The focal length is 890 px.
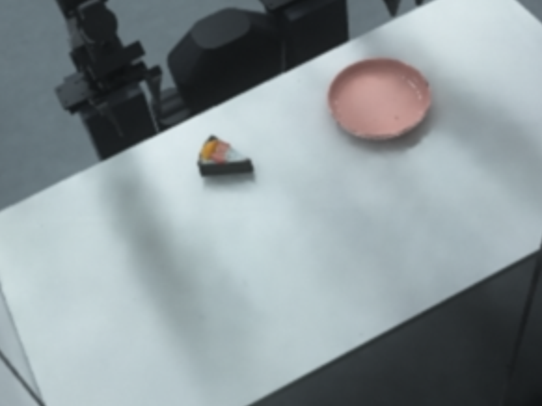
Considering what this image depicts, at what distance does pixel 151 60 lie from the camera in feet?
9.666

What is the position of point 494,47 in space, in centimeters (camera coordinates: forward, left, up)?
(183.2, -44.9, 31.6)

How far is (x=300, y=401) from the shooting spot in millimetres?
2256

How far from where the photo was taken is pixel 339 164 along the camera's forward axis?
171.5 cm

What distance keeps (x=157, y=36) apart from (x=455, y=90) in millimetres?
1477

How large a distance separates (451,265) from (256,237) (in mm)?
346

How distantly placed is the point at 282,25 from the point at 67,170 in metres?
1.019

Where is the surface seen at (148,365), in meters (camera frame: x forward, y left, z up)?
(1.529, 0.212, -0.278)

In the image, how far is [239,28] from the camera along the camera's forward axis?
1938 millimetres

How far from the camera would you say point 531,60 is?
1803mm

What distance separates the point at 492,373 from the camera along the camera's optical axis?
2.249 metres

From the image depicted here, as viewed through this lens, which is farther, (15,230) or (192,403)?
(15,230)

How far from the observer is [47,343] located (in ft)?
5.154

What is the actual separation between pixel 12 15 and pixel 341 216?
1.974 metres

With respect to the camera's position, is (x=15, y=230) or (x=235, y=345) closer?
(x=235, y=345)

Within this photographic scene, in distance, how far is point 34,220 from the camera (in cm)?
171.9
